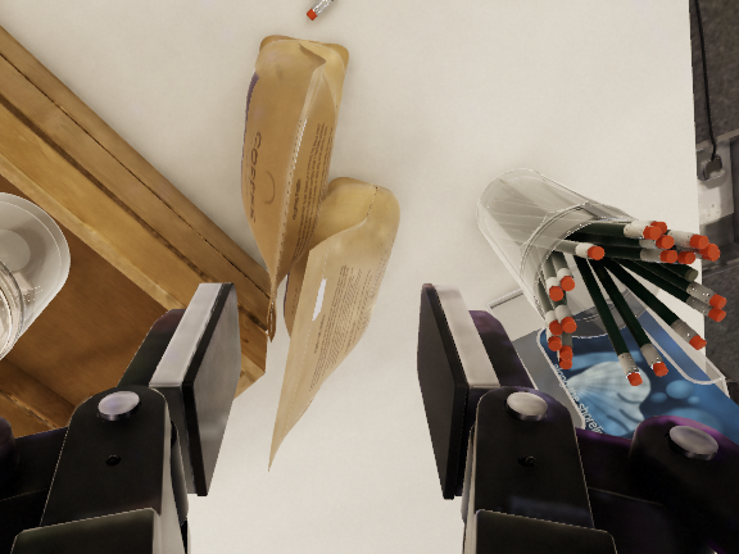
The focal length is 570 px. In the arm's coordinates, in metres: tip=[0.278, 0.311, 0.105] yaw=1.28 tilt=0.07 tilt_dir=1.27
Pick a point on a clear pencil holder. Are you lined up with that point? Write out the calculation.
Clear pencil holder: pixel (536, 219)
Spot straight below the gripper: (307, 150)
Offset right in the image ≈ 0.142 m
Offset up in the image ≈ -0.055 m
Image right, in the arm's axes = (cos(yaw), sin(yaw)) = (cos(1.28), sin(1.28)) = (0.287, 0.958)
Image up, in the arm's axes = (-sin(yaw), cos(yaw)) = (-0.958, 0.287)
Move = offset right · image right + offset up · image up = 0.142 · (0.287, 0.958) + (-0.055) · (-0.958, 0.287) = (0.093, 0.120) m
Goal = tip + move = (0.278, 0.311) + (0.093, 0.120) = (0.371, 0.431) m
Distance to move = √(0.093² + 0.120²) = 0.152 m
Lined up (within 0.02 m)? 0.152 ≥ 0.02, so no
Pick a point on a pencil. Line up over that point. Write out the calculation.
Pencil: pixel (681, 327)
Spot straight below the gripper: (307, 150)
Offset right in the image ≈ 0.203 m
Offset up in the image ≈ -0.097 m
Image right, in the arm's axes = (cos(yaw), sin(yaw)) = (cos(1.28), sin(1.28)) = (0.287, 0.958)
Image up, in the arm's axes = (-sin(yaw), cos(yaw)) = (-0.958, 0.287)
Move = offset right · image right + offset up · image up = 0.203 · (0.287, 0.958) + (-0.097) · (-0.958, 0.287) = (0.151, 0.167) m
Goal = tip + move = (0.278, 0.311) + (0.151, 0.167) = (0.429, 0.478) m
Distance to move = √(0.151² + 0.167²) = 0.225 m
Lined up before the move (within 0.02 m)? 0.225 ≥ 0.02, so no
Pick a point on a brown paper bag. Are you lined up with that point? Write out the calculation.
Brown paper bag: pixel (348, 231)
Spot straight below the gripper: (307, 150)
Offset right in the image ≈ 0.021 m
Offset up in the image ≈ -0.047 m
Image right, in the arm's axes = (cos(yaw), sin(yaw)) = (cos(1.28), sin(1.28)) = (0.287, 0.958)
Image up, in the arm's axes = (-sin(yaw), cos(yaw)) = (-0.958, 0.287)
Move = offset right · image right + offset up · image up = 0.021 · (0.287, 0.958) + (-0.047) · (-0.958, 0.287) = (0.051, 0.007) m
Goal = tip + move = (0.278, 0.311) + (0.051, 0.007) = (0.329, 0.318) m
Distance to move = √(0.051² + 0.007²) = 0.051 m
Lined up (within 0.02 m)? 0.051 ≥ 0.02, so no
